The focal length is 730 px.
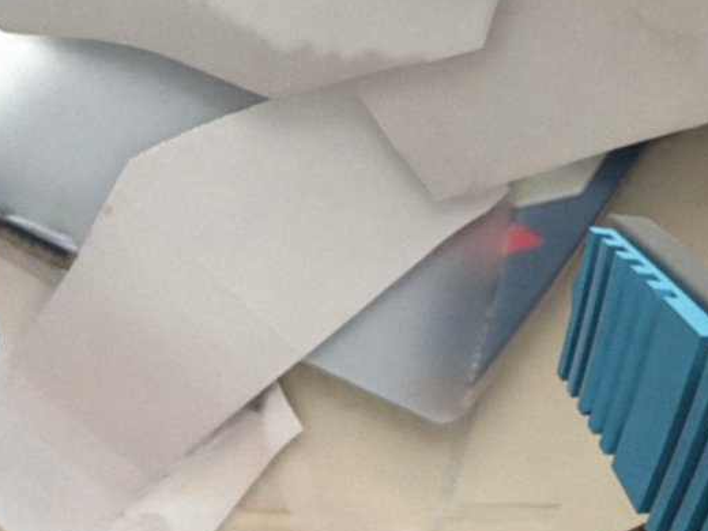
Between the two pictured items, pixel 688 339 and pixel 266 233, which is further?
pixel 266 233

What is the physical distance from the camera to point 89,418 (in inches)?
8.50

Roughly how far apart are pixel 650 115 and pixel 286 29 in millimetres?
85

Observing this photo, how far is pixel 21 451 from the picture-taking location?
0.739 ft

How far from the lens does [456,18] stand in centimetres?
14.8

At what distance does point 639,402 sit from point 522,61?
0.345 ft

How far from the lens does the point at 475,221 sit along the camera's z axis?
0.179 m

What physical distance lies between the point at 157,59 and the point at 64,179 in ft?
0.139

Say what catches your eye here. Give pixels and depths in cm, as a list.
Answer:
- white paper offcut [208,204]: 18.0 cm

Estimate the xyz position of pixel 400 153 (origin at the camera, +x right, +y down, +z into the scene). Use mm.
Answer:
(11, -26, 169)

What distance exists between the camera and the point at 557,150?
0.164 metres

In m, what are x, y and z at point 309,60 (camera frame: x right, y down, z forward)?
(-0.009, -0.046, 0.158)

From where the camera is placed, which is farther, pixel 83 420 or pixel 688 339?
pixel 83 420

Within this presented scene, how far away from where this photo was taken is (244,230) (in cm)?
18.3

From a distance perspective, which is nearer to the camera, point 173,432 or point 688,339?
point 688,339

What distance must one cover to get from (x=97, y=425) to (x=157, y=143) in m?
0.097

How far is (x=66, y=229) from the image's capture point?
0.617 ft

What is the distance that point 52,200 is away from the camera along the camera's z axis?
0.607 feet
